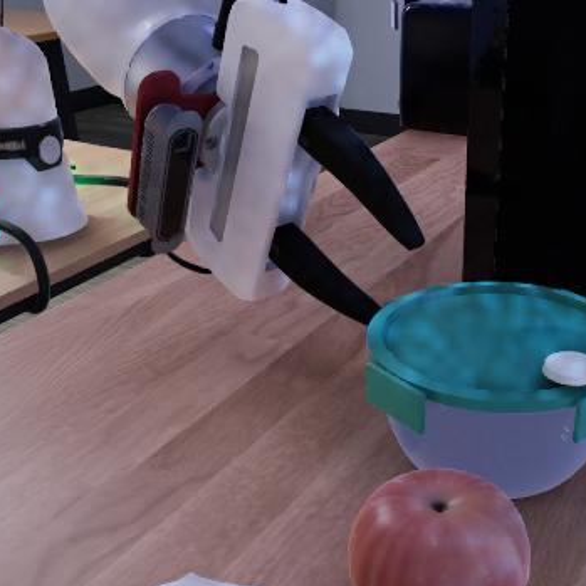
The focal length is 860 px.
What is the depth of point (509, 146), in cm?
59.8
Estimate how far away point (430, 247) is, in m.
0.786
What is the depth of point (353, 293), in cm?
55.0
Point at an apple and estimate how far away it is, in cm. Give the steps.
Location: (422, 534)
Endpoints: (347, 560), (530, 560)
Apparent size = 530 - 347 = 183 px
Physical size ≈ 7.3 cm
Depth = focal length × physical size / apparent size = 860 × 7.3 / 183 = 34.3 cm
